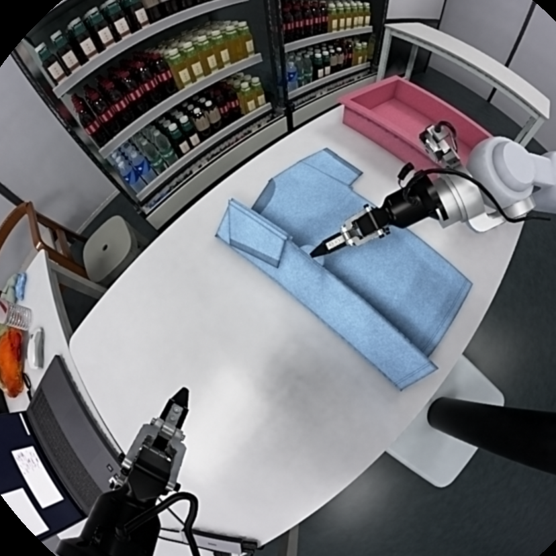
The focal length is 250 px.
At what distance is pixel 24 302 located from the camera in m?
0.50

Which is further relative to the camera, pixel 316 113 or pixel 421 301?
pixel 316 113

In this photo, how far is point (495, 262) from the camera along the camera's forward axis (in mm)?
391

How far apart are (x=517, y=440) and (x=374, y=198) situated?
2.011 feet

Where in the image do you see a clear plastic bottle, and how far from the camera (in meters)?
[25, 319], 0.446 meters

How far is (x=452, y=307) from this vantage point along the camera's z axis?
0.37m

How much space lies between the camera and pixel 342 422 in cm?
34.2

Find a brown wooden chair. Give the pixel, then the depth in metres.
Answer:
[59, 232], 0.997 metres

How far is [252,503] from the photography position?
306 mm

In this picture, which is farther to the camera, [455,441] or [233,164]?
[233,164]

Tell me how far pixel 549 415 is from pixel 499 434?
0.14 m

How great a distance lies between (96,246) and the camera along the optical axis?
887 millimetres

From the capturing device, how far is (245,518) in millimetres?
296

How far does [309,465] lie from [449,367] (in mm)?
287

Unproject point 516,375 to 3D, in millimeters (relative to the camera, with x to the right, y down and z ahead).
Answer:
(1333, 556, 884)

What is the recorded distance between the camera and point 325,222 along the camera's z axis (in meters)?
0.45

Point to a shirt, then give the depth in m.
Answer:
(417, 285), 0.394 m

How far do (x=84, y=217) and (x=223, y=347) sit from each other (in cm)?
183.9

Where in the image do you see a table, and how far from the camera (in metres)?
(471, 58), 0.789 metres

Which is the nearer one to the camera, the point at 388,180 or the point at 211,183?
the point at 388,180

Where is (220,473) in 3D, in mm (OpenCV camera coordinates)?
(-104, 329, 330)
